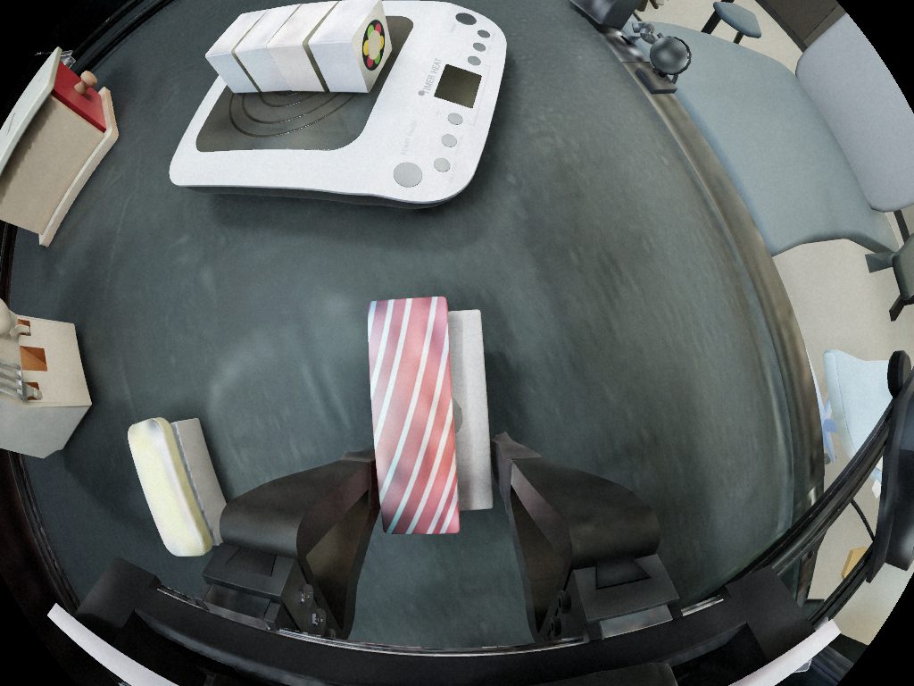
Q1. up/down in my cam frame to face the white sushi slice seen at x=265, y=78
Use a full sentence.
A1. Going by the hand-eye camera, the hand must shift toward the white sushi slice seen at x=265, y=78 up.

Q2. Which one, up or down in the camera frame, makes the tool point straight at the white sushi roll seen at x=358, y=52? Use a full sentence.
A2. For the jaws to point directly at the white sushi roll seen at x=358, y=52, the camera frame direction is up.

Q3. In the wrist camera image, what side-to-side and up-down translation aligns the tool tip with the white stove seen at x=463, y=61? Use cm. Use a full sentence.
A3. Centering the claw on the white stove seen at x=463, y=61 means moving it 1.0 cm to the right and 17.9 cm up.

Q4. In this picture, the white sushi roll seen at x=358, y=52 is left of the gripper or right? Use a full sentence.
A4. Horizontally, the white sushi roll seen at x=358, y=52 is offset from the gripper to the left.

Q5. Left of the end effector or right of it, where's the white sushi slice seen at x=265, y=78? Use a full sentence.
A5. The lateral correction needed for the white sushi slice seen at x=265, y=78 is to the left.

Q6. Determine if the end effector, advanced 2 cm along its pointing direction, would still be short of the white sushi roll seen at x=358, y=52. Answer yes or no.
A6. yes

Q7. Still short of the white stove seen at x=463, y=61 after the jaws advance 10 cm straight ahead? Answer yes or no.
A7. no

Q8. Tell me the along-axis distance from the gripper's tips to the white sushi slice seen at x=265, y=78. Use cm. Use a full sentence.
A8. Along the tool axis, the white sushi slice seen at x=265, y=78 sits beyond the tool tip by 5.3 cm.

